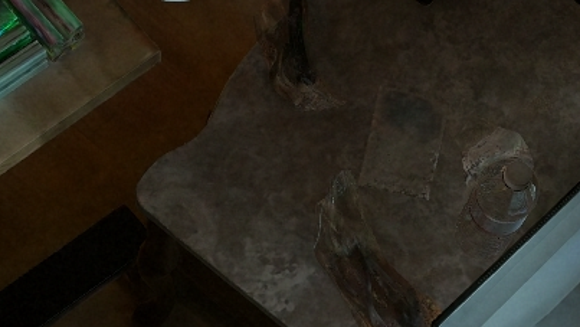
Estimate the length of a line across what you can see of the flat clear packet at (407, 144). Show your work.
True size ≈ 8.1 cm
Opposite edges: (368, 135), (438, 151)
Apparent size = √((438 - 368)² + (151 - 135)²) = 72 px
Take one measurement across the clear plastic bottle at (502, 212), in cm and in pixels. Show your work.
True size ≈ 6.4 cm
Opposite edges: (470, 191), (520, 225)
Apparent size = √((520 - 470)² + (225 - 191)²) = 60 px
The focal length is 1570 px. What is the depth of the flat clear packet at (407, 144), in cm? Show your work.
Depth = focal length · true size / apparent size = 1570 · 8.1 / 72 = 176.6 cm
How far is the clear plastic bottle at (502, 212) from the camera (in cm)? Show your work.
Depth = focal length · true size / apparent size = 1570 · 6.4 / 60 = 167.5 cm
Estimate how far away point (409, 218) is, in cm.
177.1
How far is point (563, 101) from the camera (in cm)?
185.2
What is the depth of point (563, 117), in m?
1.85
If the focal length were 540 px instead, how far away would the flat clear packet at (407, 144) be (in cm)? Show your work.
Depth = focal length · true size / apparent size = 540 · 8.1 / 72 = 60.8 cm
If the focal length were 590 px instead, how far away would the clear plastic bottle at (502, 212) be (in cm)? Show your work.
Depth = focal length · true size / apparent size = 590 · 6.4 / 60 = 62.9 cm
